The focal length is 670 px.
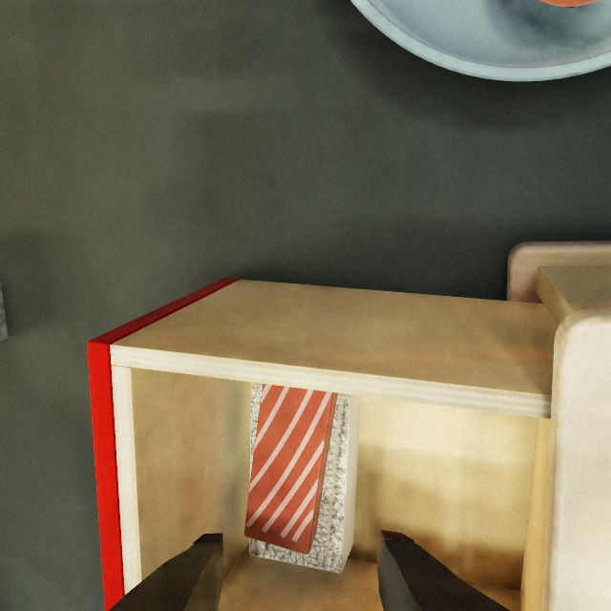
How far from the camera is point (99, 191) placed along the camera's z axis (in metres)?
0.256

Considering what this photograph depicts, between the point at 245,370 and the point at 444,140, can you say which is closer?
the point at 245,370

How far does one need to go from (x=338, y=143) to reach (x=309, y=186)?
0.71 inches

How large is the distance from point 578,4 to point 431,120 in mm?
59

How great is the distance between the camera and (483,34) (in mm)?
215

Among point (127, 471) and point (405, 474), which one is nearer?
point (127, 471)

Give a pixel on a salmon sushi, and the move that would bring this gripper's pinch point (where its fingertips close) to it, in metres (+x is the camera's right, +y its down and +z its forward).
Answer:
(300, 481), offset (-0.001, 0.000, 0.067)

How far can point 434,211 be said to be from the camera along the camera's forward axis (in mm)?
234

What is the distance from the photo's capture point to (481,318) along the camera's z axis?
0.664 ft

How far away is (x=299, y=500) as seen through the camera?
0.226m

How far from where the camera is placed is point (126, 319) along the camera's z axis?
0.266 meters

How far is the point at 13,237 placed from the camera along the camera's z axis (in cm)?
26.7

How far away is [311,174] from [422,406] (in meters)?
0.091

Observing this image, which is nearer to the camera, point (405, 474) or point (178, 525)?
point (178, 525)

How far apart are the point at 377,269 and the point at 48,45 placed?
146mm

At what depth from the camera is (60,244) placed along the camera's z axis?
0.866 ft

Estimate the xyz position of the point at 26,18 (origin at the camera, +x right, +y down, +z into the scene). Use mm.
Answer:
(-102, -105, 246)

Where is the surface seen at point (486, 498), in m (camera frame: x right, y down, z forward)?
(0.064, 0.069, 0.238)
